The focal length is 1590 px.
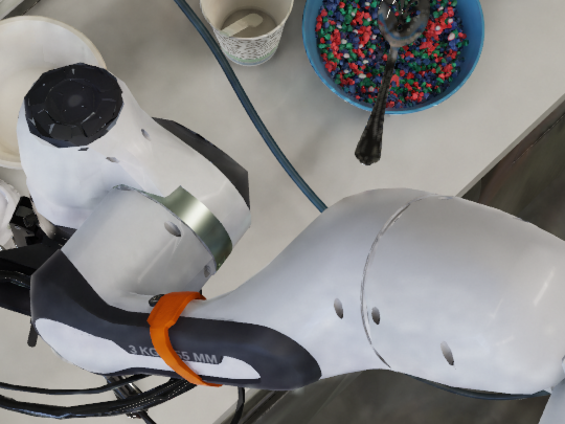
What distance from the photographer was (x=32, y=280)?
1.104 m

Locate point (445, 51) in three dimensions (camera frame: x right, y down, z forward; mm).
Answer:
(160, -157, 1554)

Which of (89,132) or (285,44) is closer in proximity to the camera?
(89,132)

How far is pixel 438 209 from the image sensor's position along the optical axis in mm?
916

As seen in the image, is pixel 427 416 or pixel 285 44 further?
pixel 427 416

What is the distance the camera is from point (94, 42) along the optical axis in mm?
1591

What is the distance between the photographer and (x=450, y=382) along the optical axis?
91.0 cm

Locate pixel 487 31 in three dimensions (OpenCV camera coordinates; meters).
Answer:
(0.206, -0.181, 1.592)

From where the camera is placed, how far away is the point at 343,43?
5.054 ft

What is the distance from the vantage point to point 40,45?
156.4 centimetres

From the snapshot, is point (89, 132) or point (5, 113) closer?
point (89, 132)

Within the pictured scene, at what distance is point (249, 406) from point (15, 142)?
0.346m

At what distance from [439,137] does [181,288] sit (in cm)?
52.8

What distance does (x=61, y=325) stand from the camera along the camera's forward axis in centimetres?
108.1

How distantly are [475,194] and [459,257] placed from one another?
76.4 centimetres

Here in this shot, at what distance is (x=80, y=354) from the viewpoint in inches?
42.94

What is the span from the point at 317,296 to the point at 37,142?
10.25 inches
